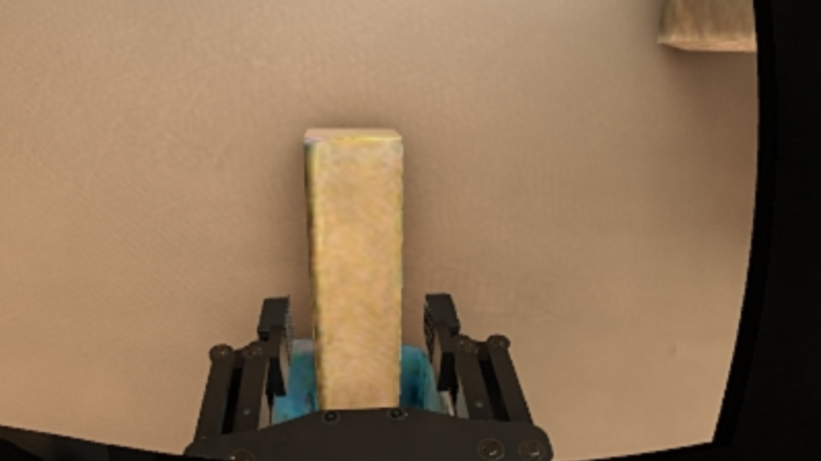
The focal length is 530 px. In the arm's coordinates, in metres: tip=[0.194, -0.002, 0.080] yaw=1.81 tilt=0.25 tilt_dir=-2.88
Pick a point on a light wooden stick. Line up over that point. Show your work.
Light wooden stick: pixel (334, 192)
Going straight down, the gripper lands at: (357, 301)
Error right in the image ≈ -0.007 m
Error up in the image ≈ 0.041 m
Image right, in the arm's axes = (cos(yaw), sin(yaw)) = (cos(1.81), sin(1.81)) = (-0.237, 0.972)
Image up, in the arm's axes = (-sin(yaw), cos(yaw)) = (-0.972, -0.237)
Move = error right × image right + error up × image up = -0.007 × (-0.237, 0.972) + 0.041 × (-0.972, -0.237) = (-0.038, -0.017) m
New position = tip + move = (0.194, -0.002) + (-0.038, -0.017) = (0.156, -0.019) m
Length of the move = √((-0.038)² + (-0.017)²) = 0.042 m
Lined up to begin with (within 0.02 m)? 0.042 ≥ 0.02, so no
